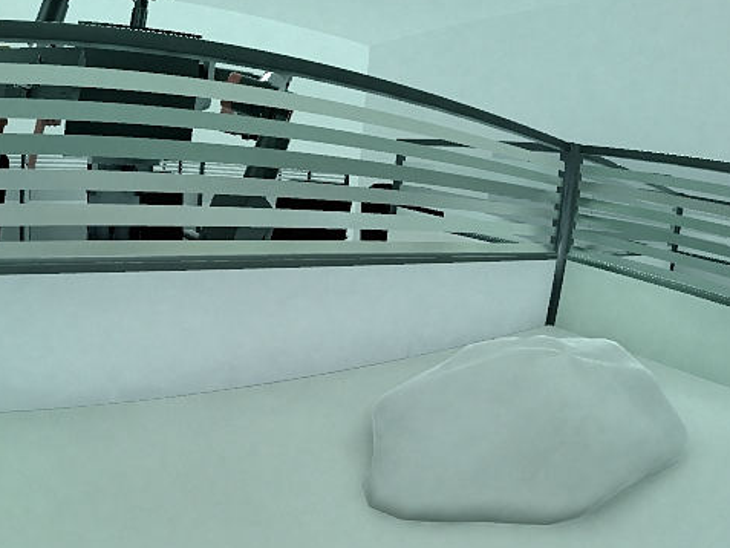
depth of pixel (x=308, y=541) (cm) ... 26.5
range to pixel (x=441, y=453) (cm) ... 32.4
range to pixel (x=680, y=486) (cm) ... 33.0
more remote of pixel (x=603, y=221) and pixel (x=358, y=438) ... pixel (x=603, y=221)
range to pixel (x=651, y=458) (cm) ... 32.8
measured depth of pixel (x=391, y=452) (cm) ... 34.7
